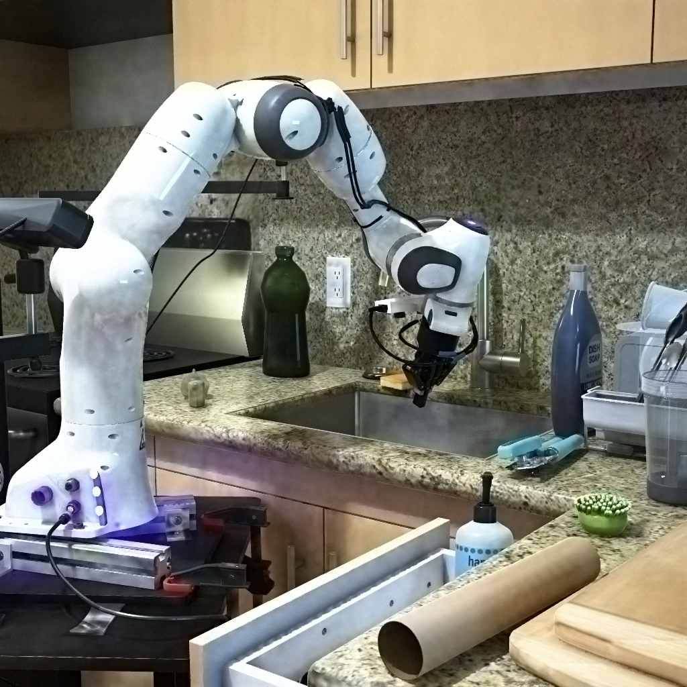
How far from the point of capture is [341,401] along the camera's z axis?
2024 mm

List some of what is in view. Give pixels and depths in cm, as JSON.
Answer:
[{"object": "metal cylinder", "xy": [509, 358], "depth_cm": 190.1}, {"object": "tap", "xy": [486, 349], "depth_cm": 193.2}, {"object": "dark blue bottle", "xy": [576, 351], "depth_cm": 154.4}, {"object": "brown paper roll", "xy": [519, 592], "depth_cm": 85.3}]

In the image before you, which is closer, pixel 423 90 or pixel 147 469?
pixel 147 469

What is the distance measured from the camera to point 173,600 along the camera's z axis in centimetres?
119.8

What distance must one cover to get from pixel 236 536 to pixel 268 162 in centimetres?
111.7

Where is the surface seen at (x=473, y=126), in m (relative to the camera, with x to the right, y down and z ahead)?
(0.264, -0.442, 1.966)

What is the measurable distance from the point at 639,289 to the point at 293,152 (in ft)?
2.62

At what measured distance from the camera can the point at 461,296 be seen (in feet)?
5.45

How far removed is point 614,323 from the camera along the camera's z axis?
1.84 meters

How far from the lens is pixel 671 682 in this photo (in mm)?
735

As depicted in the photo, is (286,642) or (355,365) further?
(355,365)

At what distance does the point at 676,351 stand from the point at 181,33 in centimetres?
123.7

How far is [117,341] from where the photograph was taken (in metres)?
1.25

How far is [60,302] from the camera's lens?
2.72m

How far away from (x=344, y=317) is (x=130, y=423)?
3.239 feet

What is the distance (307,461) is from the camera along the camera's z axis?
60.23 inches

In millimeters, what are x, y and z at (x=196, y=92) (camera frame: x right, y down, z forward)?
(-196, -335, 1289)

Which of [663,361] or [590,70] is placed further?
[590,70]
